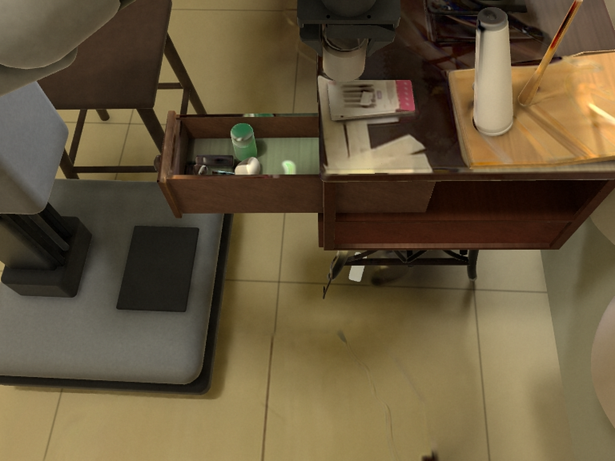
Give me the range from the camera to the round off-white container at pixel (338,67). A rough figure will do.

63 cm

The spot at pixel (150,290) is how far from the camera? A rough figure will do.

116 cm

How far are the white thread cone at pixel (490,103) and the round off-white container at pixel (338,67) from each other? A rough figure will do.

18 cm

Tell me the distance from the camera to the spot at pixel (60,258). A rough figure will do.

108 cm

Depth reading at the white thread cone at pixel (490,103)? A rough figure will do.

60 cm

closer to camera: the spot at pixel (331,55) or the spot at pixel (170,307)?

the spot at pixel (331,55)

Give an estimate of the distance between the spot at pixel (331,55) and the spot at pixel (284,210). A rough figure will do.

22 cm

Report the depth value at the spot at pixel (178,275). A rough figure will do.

117 cm

